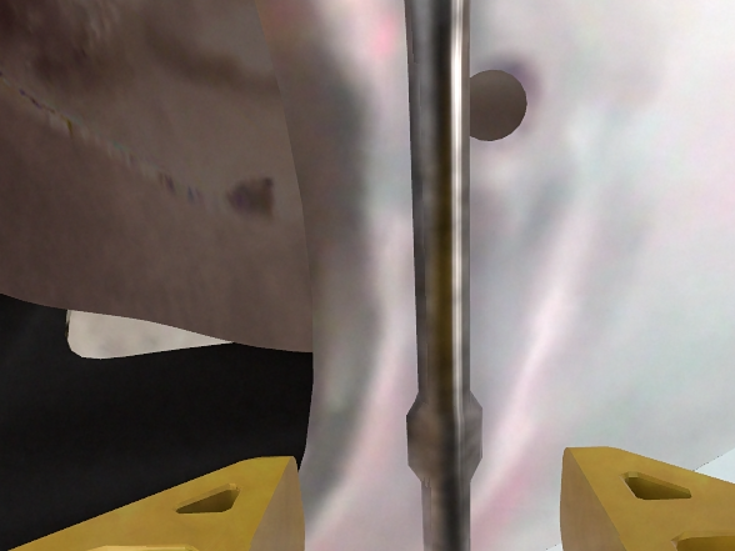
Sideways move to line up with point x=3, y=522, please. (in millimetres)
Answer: Left 117mm.
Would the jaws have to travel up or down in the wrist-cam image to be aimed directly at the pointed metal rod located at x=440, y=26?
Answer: Up.
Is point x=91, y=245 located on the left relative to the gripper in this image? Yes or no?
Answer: Yes.
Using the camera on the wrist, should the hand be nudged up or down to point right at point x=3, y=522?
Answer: Down.
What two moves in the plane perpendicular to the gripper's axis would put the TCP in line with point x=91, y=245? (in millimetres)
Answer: Left 127mm, then down 103mm.
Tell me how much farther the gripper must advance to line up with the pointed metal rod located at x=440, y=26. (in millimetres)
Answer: 18mm.
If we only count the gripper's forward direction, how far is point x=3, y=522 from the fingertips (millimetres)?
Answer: 104mm.
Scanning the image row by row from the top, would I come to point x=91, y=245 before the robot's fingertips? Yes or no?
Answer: Yes.
